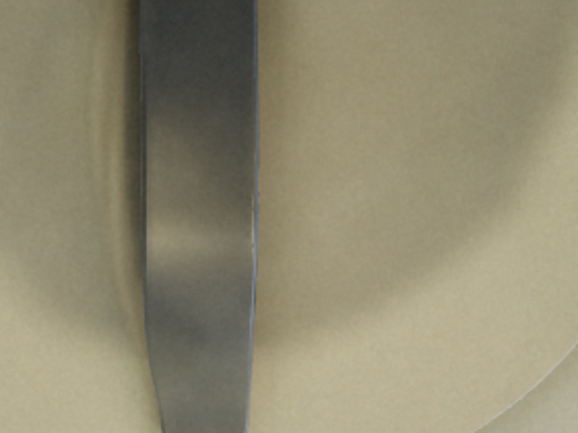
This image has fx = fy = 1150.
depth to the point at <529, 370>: 283 millimeters
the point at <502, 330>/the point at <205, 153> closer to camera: the point at <205, 153>
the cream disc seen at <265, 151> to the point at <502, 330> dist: 76 millimeters
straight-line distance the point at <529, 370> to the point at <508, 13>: 94 millimeters
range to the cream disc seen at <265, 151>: 244 millimeters
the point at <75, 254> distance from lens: 256 millimeters
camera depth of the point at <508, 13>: 232 millimeters
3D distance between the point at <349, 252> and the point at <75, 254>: 62 millimeters
